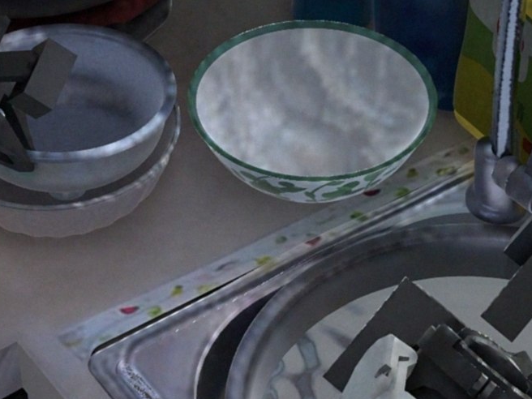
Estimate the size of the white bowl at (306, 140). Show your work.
Physical size ≈ 18.4 cm
Edges: (188, 111), (436, 111)
Apparent size = 436 − 188 = 248 px
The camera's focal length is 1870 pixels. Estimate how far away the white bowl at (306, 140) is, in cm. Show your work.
Depth = focal length × physical size ÷ apparent size = 1870 × 18.4 ÷ 248 = 138.7 cm
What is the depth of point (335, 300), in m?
1.375
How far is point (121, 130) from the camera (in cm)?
139.0
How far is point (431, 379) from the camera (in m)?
0.794
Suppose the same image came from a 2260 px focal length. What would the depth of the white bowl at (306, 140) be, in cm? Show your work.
Depth = focal length × physical size ÷ apparent size = 2260 × 18.4 ÷ 248 = 167.7 cm
